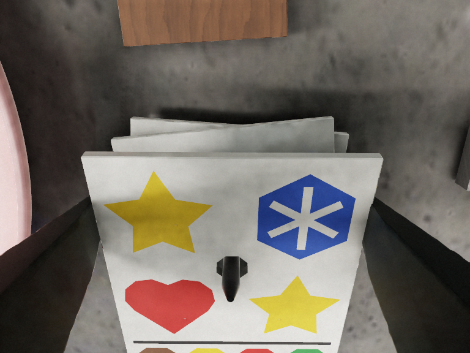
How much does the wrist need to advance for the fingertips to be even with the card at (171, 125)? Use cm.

2.9 cm

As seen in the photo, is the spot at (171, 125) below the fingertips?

no

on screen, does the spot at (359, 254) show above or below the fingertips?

below

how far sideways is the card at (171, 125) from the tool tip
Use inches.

left: 0.8 in

